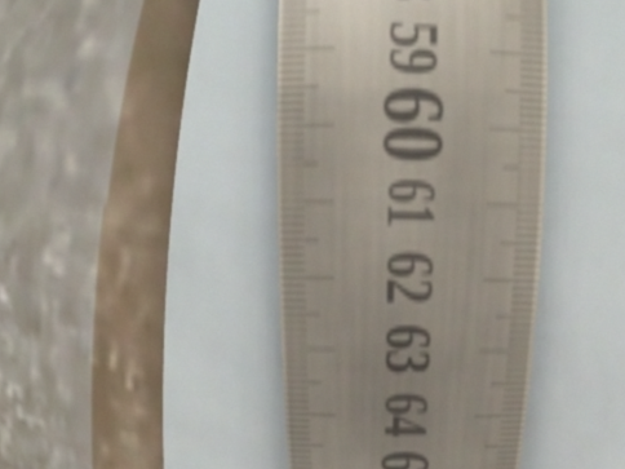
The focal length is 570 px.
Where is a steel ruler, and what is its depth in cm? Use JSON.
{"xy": [452, 279], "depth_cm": 7.5}
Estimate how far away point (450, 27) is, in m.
0.067
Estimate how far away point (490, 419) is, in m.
0.080
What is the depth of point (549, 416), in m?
0.083
